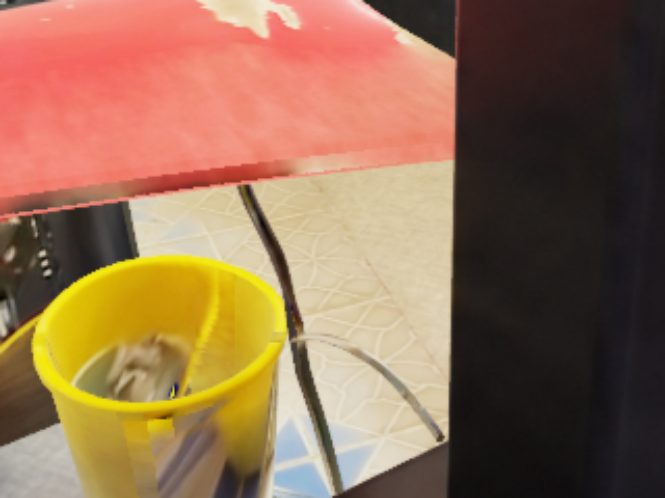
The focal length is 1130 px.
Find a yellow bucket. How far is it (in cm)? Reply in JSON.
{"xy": [136, 343], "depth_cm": 151.3}
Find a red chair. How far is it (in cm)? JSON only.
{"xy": [23, 100], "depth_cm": 87.4}
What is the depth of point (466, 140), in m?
0.66
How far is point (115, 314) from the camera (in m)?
1.48
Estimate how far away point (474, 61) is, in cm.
63.7
